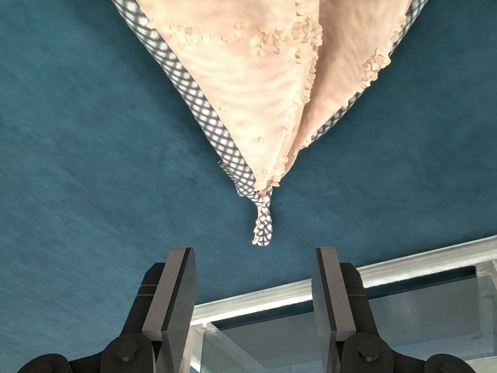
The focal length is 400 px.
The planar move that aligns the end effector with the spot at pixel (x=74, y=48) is 0.062 meters to the left and 0.068 meters up.
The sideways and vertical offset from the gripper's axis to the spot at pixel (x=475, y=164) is 0.097 meters to the right and 0.016 meters up.
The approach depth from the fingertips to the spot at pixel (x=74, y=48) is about 0.040 meters.
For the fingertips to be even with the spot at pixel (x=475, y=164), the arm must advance 0.054 meters.
